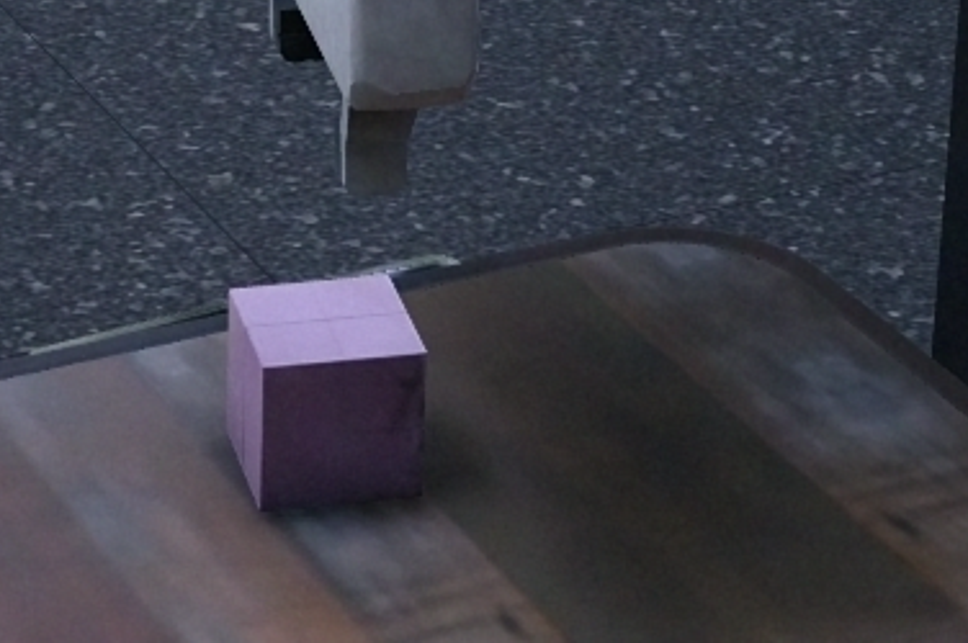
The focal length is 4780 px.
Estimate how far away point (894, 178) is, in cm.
314.2
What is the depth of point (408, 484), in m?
1.412
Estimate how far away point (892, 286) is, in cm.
300.4
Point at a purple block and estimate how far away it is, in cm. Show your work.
Location: (325, 363)
Endpoints: (316, 280), (337, 503)
Span in pixels = √((337 − 316)² + (503 − 280)²) = 224 px
Real span ≈ 6.8 cm
Distance = focal length × real span ÷ span in pixels = 4780 × 6.8 ÷ 224 = 145.1 cm
